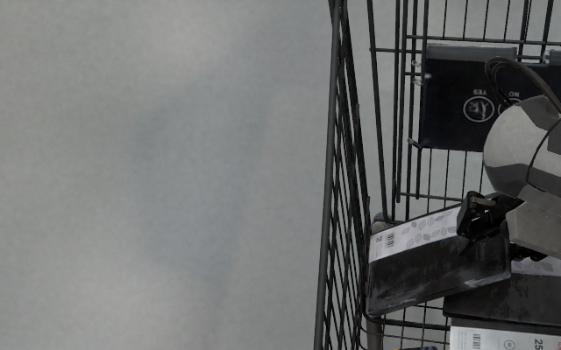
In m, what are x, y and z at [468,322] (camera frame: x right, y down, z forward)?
(0.245, 0.192, 1.008)

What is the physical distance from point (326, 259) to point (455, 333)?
1.028 feet

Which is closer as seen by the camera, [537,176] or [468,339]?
[537,176]

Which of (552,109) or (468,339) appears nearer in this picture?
(552,109)

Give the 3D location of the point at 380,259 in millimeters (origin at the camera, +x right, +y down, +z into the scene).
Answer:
(144, 122, 1113)

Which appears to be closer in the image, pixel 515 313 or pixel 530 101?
pixel 530 101

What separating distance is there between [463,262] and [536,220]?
0.204 metres

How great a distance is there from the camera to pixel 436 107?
1.024m

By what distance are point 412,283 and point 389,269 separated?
0.172ft

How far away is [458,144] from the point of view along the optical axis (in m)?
1.047

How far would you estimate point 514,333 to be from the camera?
38.88 inches

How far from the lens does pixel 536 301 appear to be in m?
1.024

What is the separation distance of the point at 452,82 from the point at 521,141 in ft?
1.034

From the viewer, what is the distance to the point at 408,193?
3.695ft

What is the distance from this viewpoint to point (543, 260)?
106.7 centimetres

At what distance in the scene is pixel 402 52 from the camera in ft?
3.249

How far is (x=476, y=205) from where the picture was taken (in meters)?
0.925
